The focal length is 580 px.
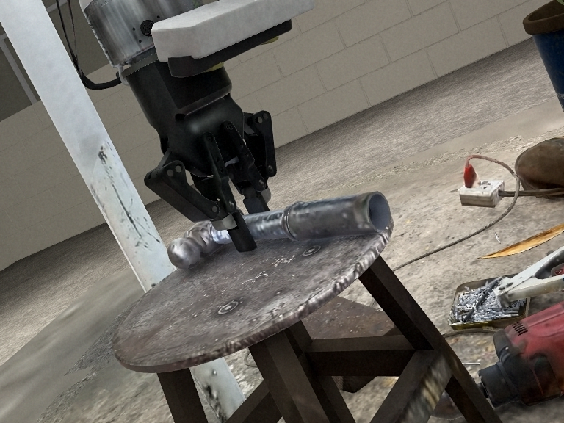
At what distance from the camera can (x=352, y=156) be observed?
2.25 metres

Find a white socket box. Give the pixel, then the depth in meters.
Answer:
(473, 183), 1.027 meters

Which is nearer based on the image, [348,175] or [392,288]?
[392,288]

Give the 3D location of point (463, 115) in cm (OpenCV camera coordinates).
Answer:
(63.3, -33.5, 203.8)

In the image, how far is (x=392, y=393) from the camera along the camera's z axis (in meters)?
0.46

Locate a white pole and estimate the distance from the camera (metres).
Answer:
(36, 35), 0.613 metres

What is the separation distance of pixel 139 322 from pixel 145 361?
8.2 centimetres

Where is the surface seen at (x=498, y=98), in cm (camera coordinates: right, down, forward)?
(75.6, -39.4, 203.9)

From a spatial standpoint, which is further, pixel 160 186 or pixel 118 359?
pixel 160 186

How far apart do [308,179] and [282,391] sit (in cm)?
184.2

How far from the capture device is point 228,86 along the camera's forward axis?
465 millimetres

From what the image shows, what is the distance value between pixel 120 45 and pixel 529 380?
47.4cm

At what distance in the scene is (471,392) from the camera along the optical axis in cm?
51.3

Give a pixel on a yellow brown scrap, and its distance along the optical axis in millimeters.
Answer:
(529,244), 890 millimeters

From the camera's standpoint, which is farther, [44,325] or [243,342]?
[44,325]

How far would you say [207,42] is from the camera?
37.6 centimetres

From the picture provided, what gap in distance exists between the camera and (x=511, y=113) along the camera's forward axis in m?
1.75

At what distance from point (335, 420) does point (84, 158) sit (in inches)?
15.97

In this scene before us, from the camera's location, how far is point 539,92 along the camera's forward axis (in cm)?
185.3

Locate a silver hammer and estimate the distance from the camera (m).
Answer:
(299,221), 0.444 m

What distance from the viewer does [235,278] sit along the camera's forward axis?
1.498ft
